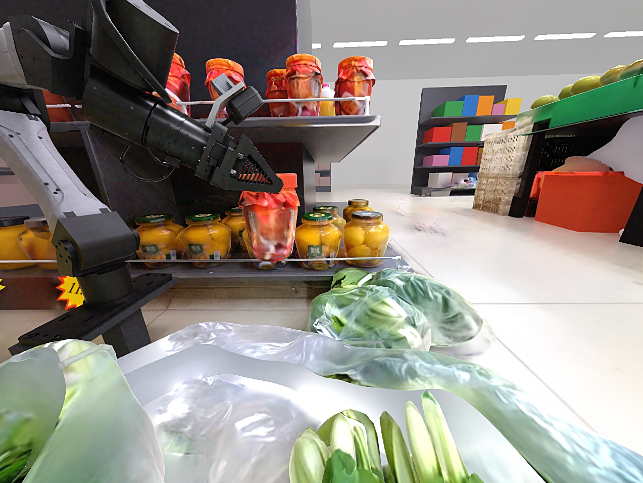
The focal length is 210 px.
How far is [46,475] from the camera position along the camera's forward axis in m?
0.129

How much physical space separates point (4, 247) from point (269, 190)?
0.829m

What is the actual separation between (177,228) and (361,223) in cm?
51.8

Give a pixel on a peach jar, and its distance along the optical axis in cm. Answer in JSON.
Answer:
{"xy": [358, 235], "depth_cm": 53.7}

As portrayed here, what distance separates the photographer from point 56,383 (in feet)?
0.656

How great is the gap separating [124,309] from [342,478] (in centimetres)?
40.5

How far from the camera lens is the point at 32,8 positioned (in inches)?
23.67

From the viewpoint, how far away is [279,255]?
0.334m

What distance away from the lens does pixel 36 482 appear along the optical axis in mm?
125

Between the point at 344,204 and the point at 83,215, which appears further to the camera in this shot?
the point at 344,204

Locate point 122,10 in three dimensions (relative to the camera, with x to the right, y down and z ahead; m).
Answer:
(-0.162, -0.188, 0.170)

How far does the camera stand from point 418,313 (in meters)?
0.344

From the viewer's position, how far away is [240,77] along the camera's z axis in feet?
1.690

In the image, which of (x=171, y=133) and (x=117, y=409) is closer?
(x=117, y=409)

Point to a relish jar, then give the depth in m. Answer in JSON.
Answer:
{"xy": [277, 239], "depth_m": 0.319}

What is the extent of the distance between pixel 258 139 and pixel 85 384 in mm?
619

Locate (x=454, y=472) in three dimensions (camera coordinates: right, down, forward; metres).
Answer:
(0.106, 0.183, 0.167)

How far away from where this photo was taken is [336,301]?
383 millimetres

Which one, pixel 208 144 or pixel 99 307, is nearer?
pixel 208 144
